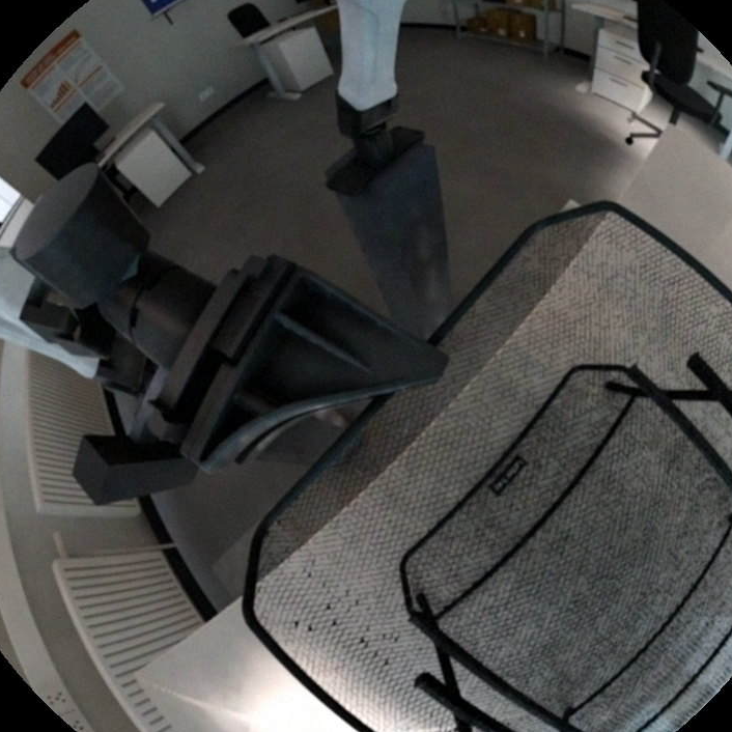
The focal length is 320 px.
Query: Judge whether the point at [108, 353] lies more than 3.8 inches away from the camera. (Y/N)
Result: Y
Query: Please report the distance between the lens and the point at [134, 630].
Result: about 23.1 inches
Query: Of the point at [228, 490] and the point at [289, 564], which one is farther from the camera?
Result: the point at [228, 490]
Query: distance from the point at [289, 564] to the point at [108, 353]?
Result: about 11.1 inches
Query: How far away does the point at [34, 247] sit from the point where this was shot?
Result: about 3.1 inches
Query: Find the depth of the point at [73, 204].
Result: about 3.3 inches
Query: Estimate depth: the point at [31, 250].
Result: about 3.1 inches
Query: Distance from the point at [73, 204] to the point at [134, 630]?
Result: about 47.5 inches
